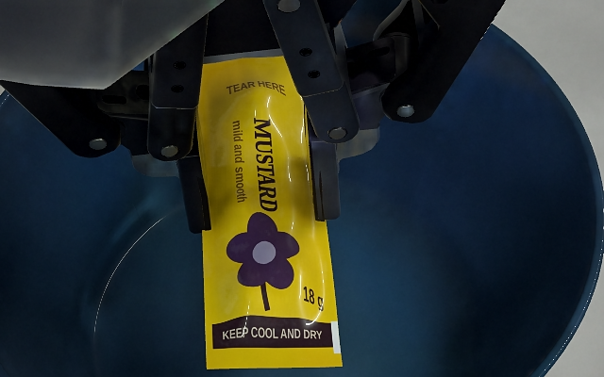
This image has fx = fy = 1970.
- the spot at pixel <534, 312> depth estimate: 54.2 centimetres.
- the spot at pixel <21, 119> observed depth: 56.2 centimetres.
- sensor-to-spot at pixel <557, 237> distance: 54.3 centimetres.
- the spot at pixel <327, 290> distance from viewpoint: 53.9 centimetres.
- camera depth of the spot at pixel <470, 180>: 58.2 centimetres.
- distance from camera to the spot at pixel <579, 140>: 53.7 centimetres.
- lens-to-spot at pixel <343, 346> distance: 57.8 centimetres.
